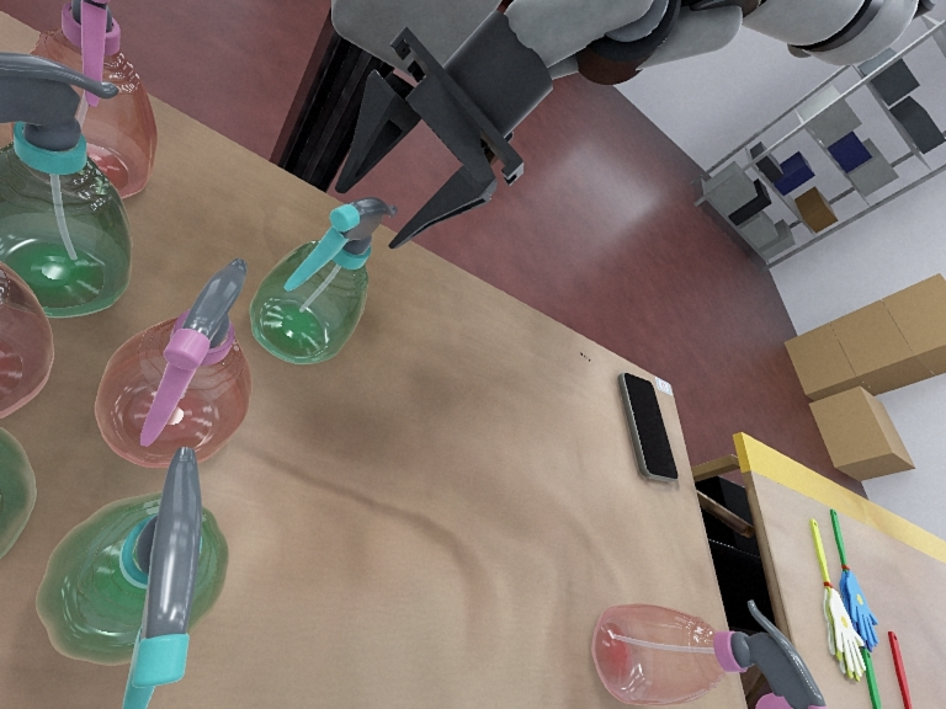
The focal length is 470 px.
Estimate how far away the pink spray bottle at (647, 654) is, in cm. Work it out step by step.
Real size ≈ 11.4 cm
Edges: (592, 654), (715, 654)
Size in pixels = 715 - 592 = 123 px
Depth = focal length * real size / size in pixels = 470 * 11.4 / 123 = 43.6 cm
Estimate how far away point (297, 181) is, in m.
0.53
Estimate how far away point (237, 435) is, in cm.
37.3
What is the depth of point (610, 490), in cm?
61.3
